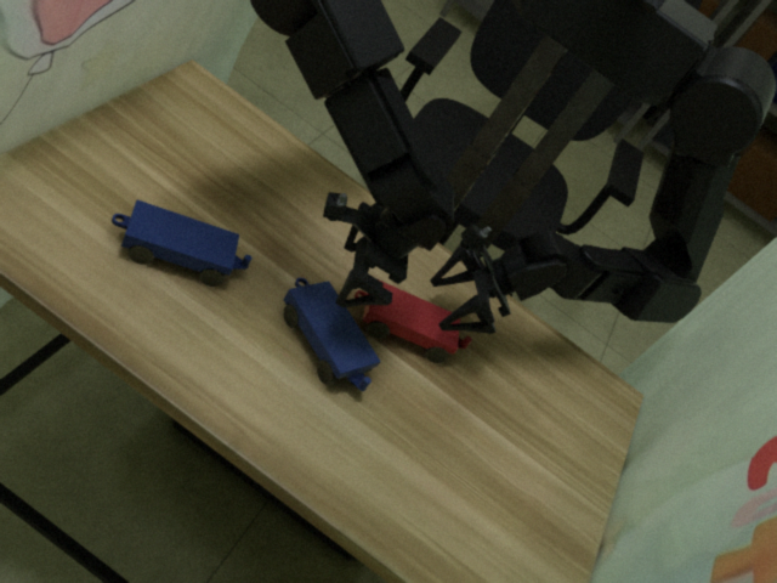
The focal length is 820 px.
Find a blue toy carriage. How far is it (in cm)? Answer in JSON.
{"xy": [304, 307], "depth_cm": 114.5}
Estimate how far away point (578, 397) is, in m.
1.357
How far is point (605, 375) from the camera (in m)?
1.427
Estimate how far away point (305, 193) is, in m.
1.377
